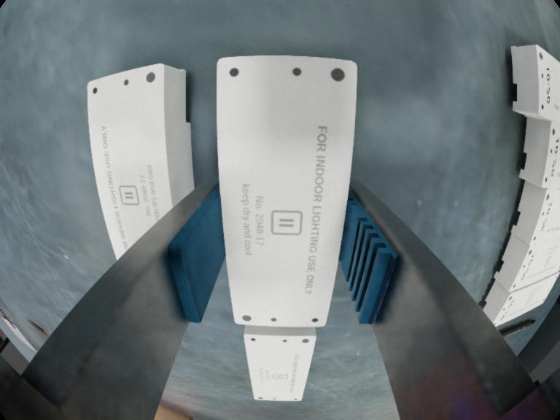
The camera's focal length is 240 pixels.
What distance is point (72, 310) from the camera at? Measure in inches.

Depth: 0.8 inches.

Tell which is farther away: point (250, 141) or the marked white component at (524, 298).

The marked white component at (524, 298), it's more distant.

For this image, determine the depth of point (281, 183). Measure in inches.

Somewhere near 2.6 inches.

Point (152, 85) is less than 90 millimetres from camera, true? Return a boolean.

True

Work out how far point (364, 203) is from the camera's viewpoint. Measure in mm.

61 millimetres.

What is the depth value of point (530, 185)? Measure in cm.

Its depth is about 8.7 centimetres.

